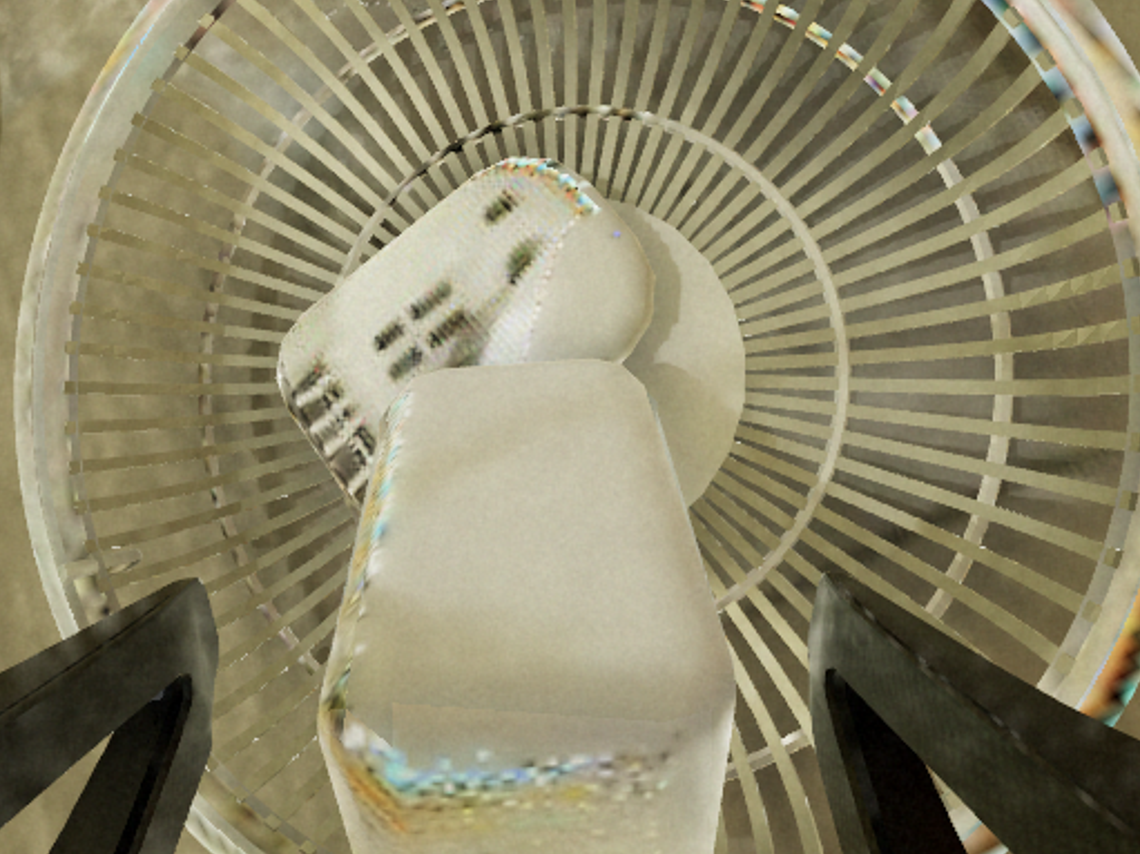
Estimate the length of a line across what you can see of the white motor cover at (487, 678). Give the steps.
Actual size ≈ 5.1 cm
Endpoints: (319, 696), (731, 653)
Size in pixels = √((731 − 319)² + (696 − 653)²) = 414 px
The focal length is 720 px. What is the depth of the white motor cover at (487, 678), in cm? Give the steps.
Depth = focal length × actual size ÷ size in pixels = 720 × 5.1 ÷ 414 = 8.9 cm
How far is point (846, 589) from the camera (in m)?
0.091
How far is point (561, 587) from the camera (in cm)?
9.4
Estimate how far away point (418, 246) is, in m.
0.164
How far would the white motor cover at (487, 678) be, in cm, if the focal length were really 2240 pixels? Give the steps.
Depth = focal length × actual size ÷ size in pixels = 2240 × 5.1 ÷ 414 = 27.6 cm
